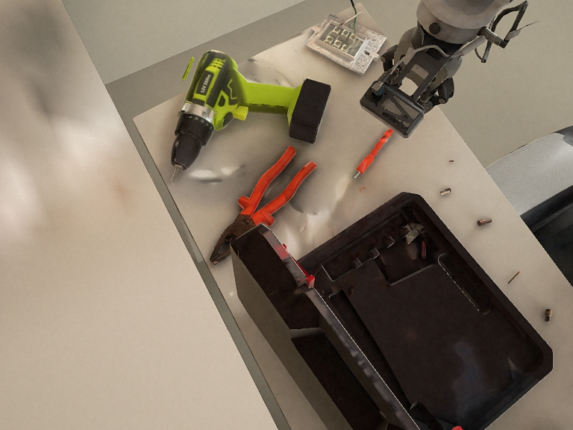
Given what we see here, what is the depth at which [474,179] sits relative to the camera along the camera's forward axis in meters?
0.803

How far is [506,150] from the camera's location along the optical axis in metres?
1.698

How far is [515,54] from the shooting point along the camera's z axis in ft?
6.006

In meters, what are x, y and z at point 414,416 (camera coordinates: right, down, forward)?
(0.161, 0.254, 0.656)

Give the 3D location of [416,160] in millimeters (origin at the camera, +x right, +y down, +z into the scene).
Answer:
(202, -85, 808)

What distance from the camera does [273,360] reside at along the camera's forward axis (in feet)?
2.267

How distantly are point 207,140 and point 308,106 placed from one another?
15.9 centimetres

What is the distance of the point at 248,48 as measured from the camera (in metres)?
1.776

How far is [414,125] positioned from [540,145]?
2.906ft

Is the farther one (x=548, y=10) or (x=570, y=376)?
(x=548, y=10)

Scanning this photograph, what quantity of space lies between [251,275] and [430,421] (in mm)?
362

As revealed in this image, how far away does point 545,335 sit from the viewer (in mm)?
727

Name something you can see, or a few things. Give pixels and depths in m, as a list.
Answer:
- green cordless drill (226,94): 0.768 m
- orange handled pliers (271,175): 0.766 m

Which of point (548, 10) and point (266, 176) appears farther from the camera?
point (548, 10)

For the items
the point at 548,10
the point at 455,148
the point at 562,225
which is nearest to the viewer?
the point at 455,148

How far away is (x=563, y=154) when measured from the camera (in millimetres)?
1283

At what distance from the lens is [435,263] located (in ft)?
2.355

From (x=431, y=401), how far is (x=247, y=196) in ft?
1.228
